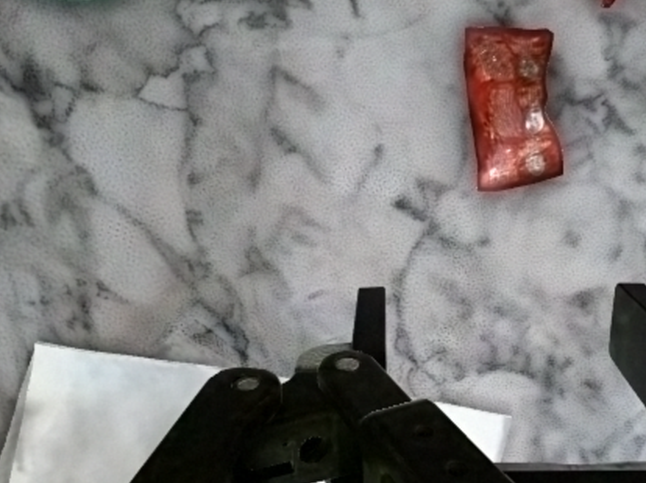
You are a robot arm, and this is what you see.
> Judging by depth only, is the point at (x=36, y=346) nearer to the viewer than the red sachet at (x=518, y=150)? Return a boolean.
False
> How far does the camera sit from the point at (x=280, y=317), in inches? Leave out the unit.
11.4
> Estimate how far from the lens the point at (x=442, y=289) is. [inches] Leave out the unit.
11.0
